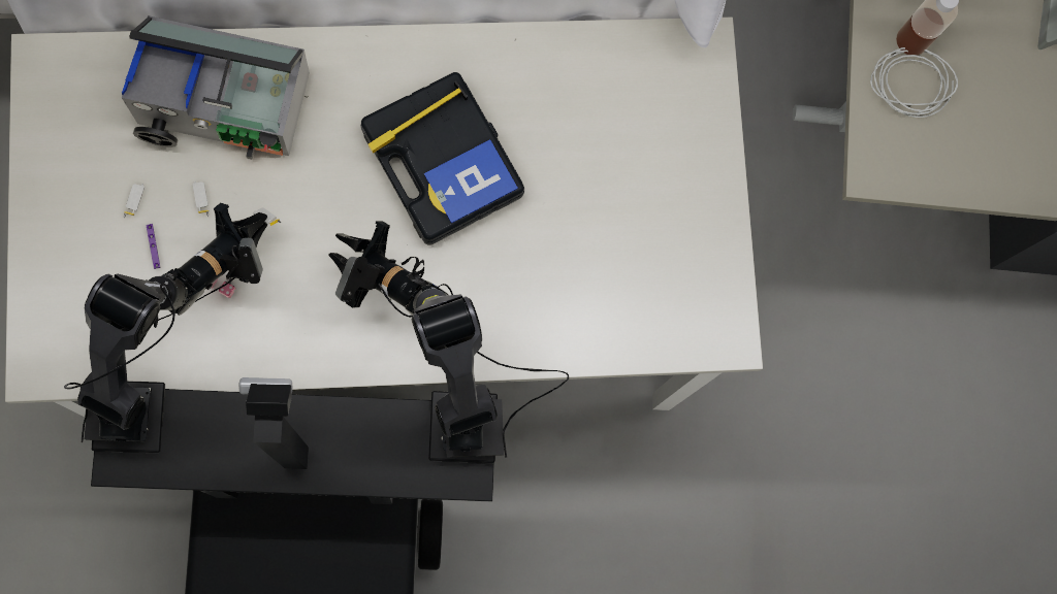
- How long is it, the blue parking panel?
- About 0.15 m.
- open gripper how much for the blue parking panel?
- About 0.10 m.
